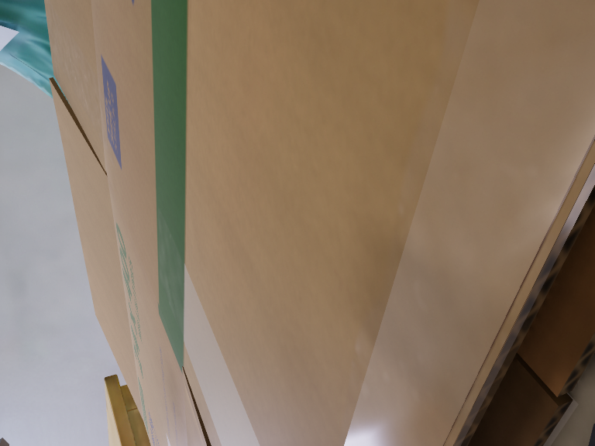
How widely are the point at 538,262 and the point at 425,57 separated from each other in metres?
0.03

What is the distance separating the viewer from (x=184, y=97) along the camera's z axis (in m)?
0.20

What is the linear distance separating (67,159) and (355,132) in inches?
18.62

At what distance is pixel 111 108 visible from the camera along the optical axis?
13.07 inches

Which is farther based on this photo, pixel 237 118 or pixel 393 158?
pixel 237 118

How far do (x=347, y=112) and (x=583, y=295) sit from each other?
0.05 m

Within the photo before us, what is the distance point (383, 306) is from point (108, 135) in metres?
0.29

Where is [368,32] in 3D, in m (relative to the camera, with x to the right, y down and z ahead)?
(0.011, -0.029, 0.093)

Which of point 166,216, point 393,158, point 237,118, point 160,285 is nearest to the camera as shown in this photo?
point 393,158

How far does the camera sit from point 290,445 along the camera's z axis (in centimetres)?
16.0

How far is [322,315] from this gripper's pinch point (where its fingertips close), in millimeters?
42

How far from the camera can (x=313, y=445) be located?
0.14 meters

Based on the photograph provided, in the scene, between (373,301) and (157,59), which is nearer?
(373,301)

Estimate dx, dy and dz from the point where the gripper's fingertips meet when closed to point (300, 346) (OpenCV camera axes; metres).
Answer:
(0.004, 0.002, 0.055)

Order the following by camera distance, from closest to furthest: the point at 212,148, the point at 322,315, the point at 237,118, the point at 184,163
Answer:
the point at 322,315
the point at 237,118
the point at 212,148
the point at 184,163

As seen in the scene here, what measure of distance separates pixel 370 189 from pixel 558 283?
3.2 cm

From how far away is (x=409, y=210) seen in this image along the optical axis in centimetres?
9.1

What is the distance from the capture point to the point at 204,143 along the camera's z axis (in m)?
0.19

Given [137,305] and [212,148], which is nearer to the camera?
[212,148]

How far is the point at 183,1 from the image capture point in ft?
0.60

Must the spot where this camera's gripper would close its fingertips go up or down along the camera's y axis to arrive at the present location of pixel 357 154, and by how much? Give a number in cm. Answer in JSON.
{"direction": "up", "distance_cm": 3.8}

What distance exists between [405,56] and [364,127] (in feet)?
0.05

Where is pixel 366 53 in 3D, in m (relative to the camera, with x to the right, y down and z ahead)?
(0.011, -0.026, 0.095)

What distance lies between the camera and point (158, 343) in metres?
0.34

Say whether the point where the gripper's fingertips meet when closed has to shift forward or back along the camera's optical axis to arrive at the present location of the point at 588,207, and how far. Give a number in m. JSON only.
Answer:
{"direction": "back", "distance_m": 0.022}

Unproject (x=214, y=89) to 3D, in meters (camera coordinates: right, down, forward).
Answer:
(-0.023, -0.037, 0.169)

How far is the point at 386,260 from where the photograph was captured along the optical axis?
3.91 inches
